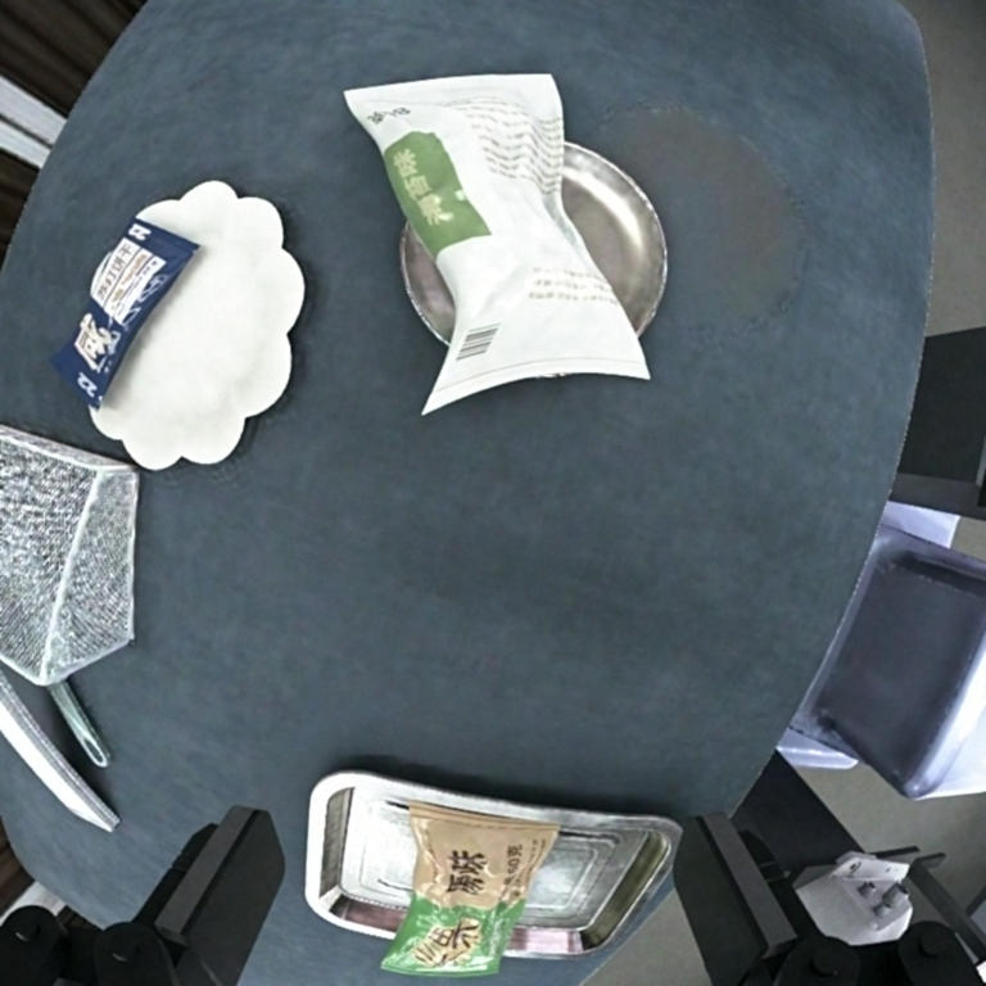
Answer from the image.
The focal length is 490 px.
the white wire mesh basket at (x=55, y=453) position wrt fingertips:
left by 261 mm, up by 81 mm, forward by 140 mm
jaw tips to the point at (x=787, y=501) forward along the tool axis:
170 mm
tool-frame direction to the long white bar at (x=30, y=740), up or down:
down
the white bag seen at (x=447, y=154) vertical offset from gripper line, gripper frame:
up by 207 mm
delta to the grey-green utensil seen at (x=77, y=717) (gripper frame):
left by 311 mm, down by 115 mm, forward by 155 mm
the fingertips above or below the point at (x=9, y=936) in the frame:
above
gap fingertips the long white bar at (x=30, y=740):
358 mm
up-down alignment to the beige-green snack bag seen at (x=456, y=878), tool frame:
down by 180 mm
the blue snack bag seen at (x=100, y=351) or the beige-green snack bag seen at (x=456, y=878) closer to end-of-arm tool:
the beige-green snack bag
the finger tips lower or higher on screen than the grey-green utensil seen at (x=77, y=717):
lower
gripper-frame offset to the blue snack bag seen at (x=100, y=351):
left by 218 mm, up by 138 mm, forward by 140 mm
